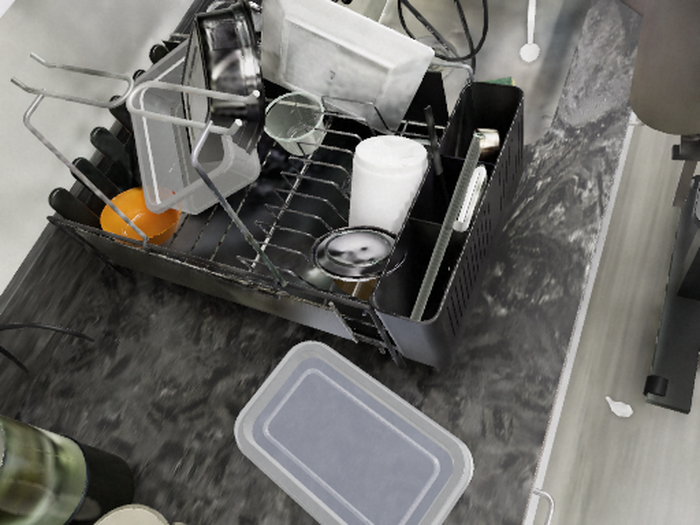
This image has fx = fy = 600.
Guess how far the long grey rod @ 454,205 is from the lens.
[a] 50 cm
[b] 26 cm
[a] 50 cm
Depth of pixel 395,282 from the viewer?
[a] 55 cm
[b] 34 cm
[a] 55 cm
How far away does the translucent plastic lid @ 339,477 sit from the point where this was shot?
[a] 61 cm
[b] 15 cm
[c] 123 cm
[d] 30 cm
[a] 61 cm
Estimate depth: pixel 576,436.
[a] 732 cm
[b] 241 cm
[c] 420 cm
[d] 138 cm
[d] 138 cm
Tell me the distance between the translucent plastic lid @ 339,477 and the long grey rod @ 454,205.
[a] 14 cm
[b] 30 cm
[b] 30 cm
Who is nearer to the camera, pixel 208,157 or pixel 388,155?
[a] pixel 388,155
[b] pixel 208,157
[a] pixel 388,155
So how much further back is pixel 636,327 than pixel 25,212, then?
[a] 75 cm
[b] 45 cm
[a] 75 cm
